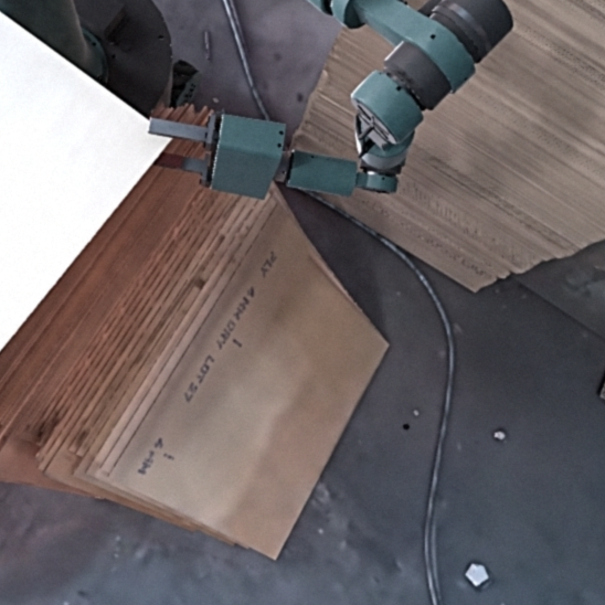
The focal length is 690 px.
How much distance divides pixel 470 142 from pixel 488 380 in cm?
81.0

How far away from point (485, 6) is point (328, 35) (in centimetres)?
150.2

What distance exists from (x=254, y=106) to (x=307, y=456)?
37.08 inches

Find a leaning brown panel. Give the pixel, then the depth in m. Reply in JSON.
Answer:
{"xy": [243, 431], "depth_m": 1.472}

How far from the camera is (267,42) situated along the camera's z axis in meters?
1.910

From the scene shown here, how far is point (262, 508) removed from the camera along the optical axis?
5.206 ft

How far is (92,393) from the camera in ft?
3.766

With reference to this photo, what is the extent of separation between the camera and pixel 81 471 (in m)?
1.173

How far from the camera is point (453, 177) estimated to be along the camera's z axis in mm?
1372

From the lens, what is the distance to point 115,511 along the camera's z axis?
162.0 centimetres

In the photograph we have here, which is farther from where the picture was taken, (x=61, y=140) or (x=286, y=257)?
(x=286, y=257)

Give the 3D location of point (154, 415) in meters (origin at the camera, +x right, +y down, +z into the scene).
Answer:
(-0.272, 0.206, 1.258)

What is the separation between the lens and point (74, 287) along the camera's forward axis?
43.58 inches

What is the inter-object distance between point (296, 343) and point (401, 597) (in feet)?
2.290

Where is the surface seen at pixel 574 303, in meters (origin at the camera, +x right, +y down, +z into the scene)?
(0.726, 0.000, 1.858)

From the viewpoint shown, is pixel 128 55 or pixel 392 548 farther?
pixel 392 548

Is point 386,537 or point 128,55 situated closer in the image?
point 128,55

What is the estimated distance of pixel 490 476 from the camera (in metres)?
1.808
